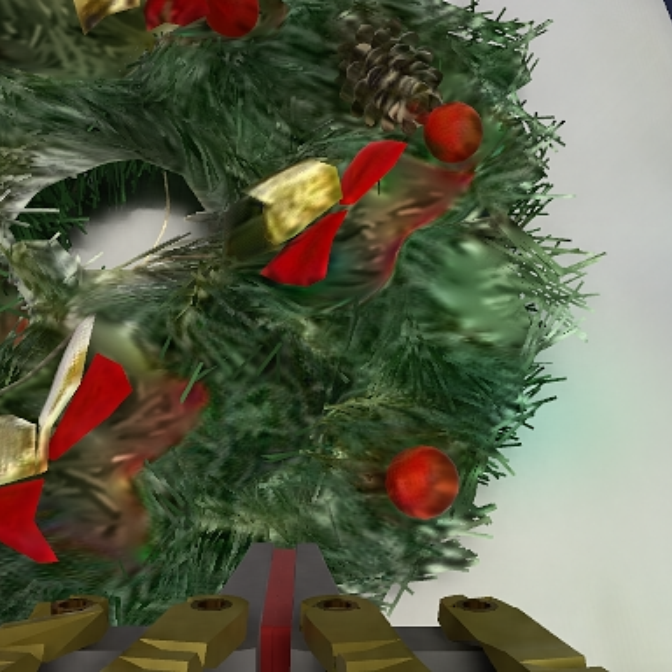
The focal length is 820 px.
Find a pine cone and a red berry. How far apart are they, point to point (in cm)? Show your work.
Pine cone: at (380, 86), depth ≈ 31.5 cm
Red berry: at (459, 126), depth ≈ 31.1 cm
Gap across the image ≈ 3.4 cm
Depth gap = 31.5 - 31.1 = 0.4 cm
Total distance = √(gap across the image² + depth gap²) = √(3.4² + 0.4²) = 3.4 cm
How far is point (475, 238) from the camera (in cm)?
30.8
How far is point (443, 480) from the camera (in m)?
0.254
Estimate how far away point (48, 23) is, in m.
0.339
